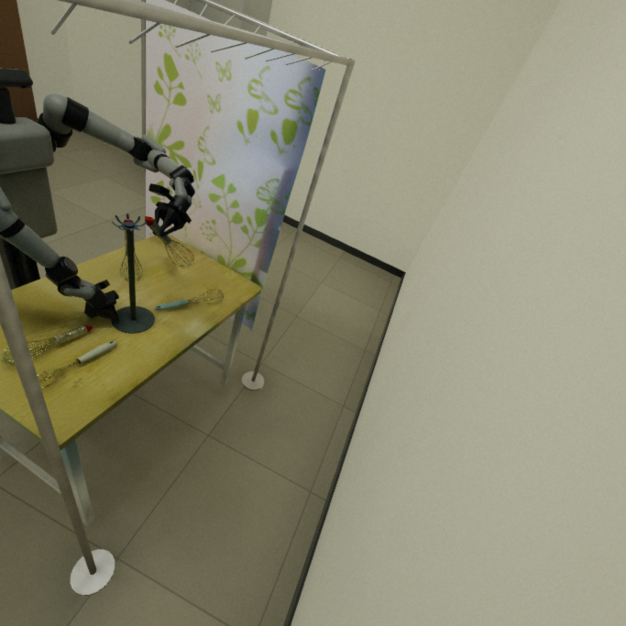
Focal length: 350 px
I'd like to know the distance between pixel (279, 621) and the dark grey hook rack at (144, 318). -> 4.2 feet
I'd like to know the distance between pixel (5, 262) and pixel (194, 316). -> 2.6 feet
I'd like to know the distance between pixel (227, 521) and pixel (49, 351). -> 3.4 feet
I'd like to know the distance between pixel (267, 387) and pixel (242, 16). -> 5.8 feet
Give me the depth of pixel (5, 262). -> Estimated at 4.6 feet.
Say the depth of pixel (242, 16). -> The depth is 3.8 feet.
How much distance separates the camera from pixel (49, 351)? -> Estimated at 3.6 feet.
